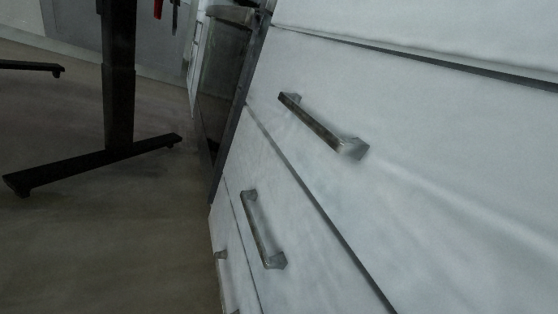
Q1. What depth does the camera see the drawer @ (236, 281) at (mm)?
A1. 385mm

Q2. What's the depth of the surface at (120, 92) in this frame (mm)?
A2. 646mm

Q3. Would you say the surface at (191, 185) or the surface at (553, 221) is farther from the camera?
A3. the surface at (191, 185)

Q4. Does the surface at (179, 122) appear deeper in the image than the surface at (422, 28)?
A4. yes

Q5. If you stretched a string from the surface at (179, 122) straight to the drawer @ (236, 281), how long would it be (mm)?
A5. 1267mm

